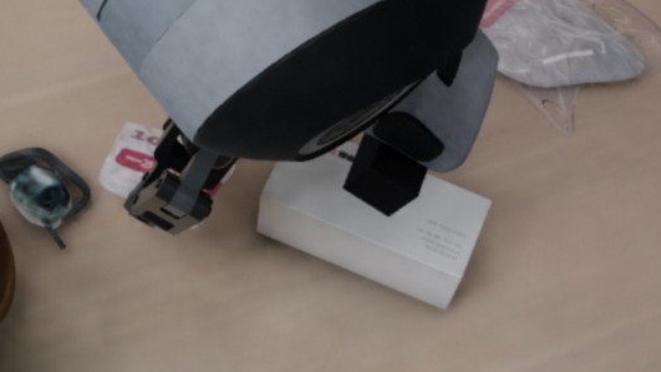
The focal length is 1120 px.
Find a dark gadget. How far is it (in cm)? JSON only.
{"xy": [47, 207], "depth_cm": 65.4}
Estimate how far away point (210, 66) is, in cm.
30.9
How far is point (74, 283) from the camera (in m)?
0.66
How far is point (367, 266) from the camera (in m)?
0.68
